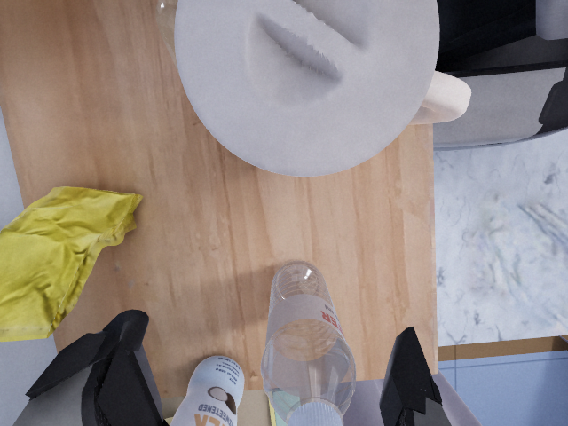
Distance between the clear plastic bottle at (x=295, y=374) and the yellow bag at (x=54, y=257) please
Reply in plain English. The distance of the clear plastic bottle at (x=295, y=374) from the yellow bag at (x=54, y=257) is about 22.5 centimetres.
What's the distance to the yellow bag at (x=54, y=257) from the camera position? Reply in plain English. Relative to the camera, the yellow bag at (x=54, y=257) sits at a depth of 26.8 centimetres.
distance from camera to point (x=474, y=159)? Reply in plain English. From the viewpoint of this photo, point (x=474, y=159) is 108.3 centimetres away.
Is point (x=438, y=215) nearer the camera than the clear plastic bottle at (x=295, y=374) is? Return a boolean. false
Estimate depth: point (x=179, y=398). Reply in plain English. The photo places point (x=179, y=398) at a depth of 44.8 centimetres.
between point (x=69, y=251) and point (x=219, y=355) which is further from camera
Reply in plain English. Looking at point (x=69, y=251) and point (x=219, y=355), the one further back is point (x=219, y=355).
